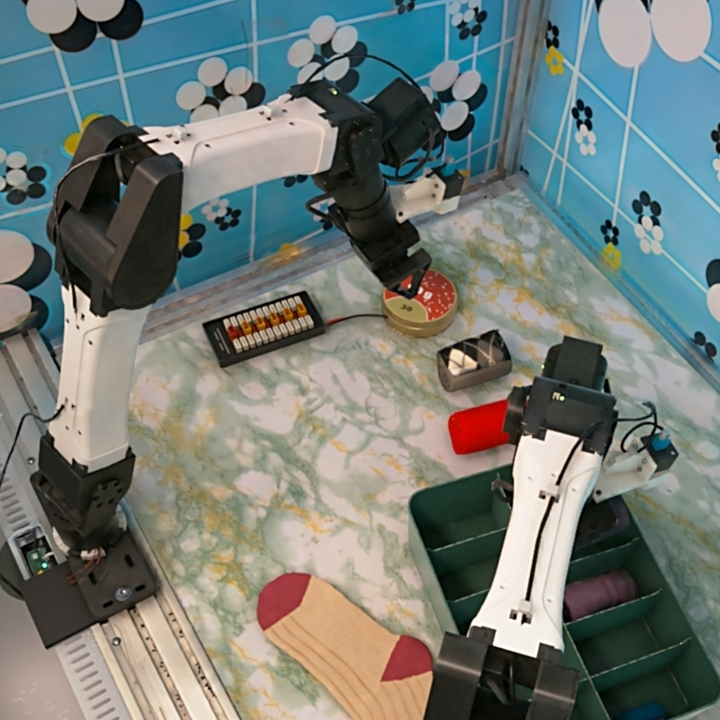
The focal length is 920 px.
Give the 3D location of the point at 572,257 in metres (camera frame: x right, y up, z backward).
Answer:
(0.301, 0.145, -1.289)

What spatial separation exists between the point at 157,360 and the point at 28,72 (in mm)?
363

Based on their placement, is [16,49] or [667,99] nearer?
[16,49]

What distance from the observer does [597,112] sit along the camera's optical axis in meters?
1.223

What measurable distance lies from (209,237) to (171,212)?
0.511 meters

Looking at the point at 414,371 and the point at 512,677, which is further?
the point at 414,371

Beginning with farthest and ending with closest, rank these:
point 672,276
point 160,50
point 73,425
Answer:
1. point 672,276
2. point 160,50
3. point 73,425

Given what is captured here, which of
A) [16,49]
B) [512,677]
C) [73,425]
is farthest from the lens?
[16,49]

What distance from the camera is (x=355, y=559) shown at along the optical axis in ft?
3.305

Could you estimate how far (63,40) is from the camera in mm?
964

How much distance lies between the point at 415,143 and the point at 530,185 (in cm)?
50.3

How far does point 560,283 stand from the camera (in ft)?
4.128

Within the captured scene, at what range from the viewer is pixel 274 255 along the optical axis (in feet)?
4.342

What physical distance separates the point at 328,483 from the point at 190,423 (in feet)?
0.611

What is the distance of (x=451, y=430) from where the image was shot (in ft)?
3.558

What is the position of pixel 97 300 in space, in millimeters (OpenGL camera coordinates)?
(-211, 47, -767)

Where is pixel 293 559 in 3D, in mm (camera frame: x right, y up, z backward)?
(-73, -220, -1008)

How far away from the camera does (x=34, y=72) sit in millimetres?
972

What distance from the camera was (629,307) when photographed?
123.2cm

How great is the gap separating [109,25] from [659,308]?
76.9 cm

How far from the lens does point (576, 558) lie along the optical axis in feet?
3.286

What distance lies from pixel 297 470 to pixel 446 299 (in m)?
0.303

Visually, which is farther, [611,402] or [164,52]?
[164,52]
